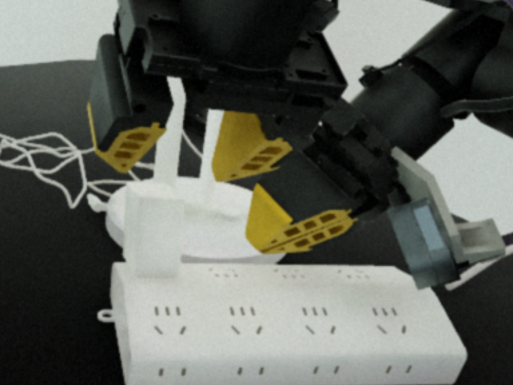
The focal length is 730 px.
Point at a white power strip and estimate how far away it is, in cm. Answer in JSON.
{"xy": [178, 346], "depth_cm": 40.7}
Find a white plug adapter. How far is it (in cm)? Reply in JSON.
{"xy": [142, 223], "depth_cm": 44.8}
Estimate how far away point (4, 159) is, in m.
0.706
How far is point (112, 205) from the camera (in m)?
0.598
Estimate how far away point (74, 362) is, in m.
0.431
